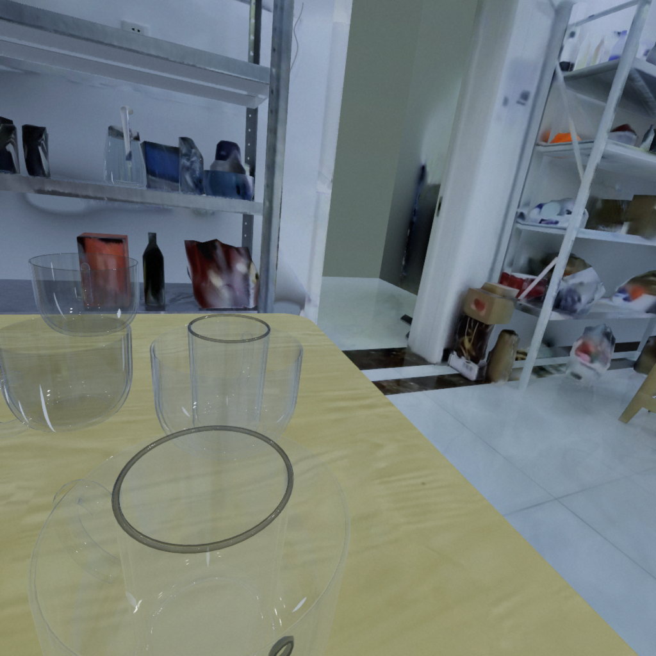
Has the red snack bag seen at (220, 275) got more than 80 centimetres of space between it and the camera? Yes
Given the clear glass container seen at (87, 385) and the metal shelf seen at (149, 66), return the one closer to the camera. The clear glass container
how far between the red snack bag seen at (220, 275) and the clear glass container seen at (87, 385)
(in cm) About 102.7 centimetres
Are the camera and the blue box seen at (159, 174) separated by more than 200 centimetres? No
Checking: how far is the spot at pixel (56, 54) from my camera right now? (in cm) About 113.8 centimetres
